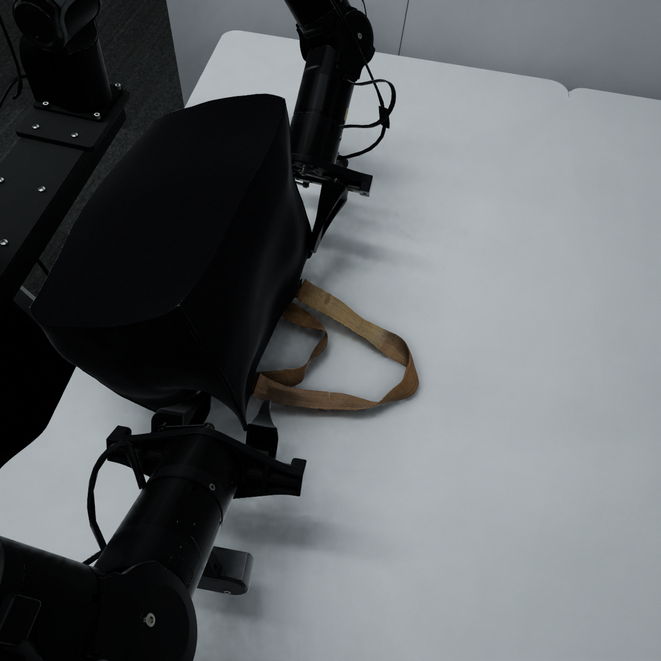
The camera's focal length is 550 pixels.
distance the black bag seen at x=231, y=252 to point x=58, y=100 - 50.8 cm.
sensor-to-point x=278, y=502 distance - 51.5 cm.
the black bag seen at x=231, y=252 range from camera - 39.7 cm.
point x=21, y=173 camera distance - 68.5 cm.
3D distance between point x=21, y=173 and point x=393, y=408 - 53.8 cm.
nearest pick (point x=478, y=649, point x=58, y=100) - Point x=478, y=649.
